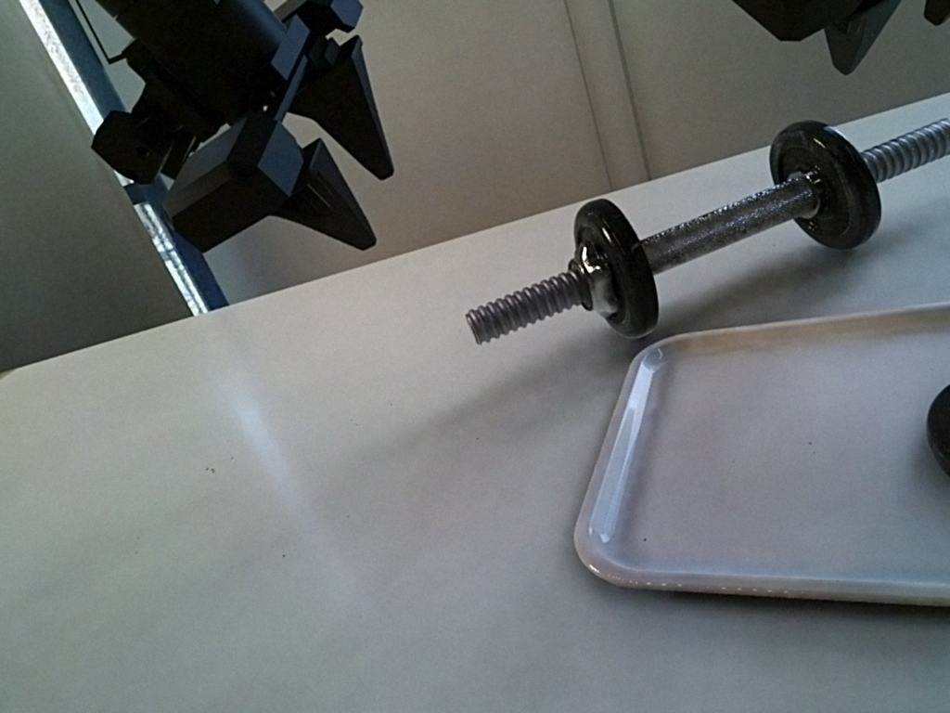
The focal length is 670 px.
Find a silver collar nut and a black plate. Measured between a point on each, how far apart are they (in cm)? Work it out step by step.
Silver collar nut: at (599, 302), depth ~ 42.6 cm
Black plate: at (628, 279), depth ~ 39.6 cm
Offset across the image ~ 1.6 cm
Depth offset = 42.6 - 39.6 = 3.0 cm
Distance = sqrt(offset across the image**2 + depth offset**2) = sqrt(1.6**2 + 3.0**2) = 3.4 cm
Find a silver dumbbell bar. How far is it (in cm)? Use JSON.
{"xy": [675, 251], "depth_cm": 43.0}
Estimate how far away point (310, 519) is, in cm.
38.4
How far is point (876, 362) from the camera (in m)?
0.334
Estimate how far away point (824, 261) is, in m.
0.458
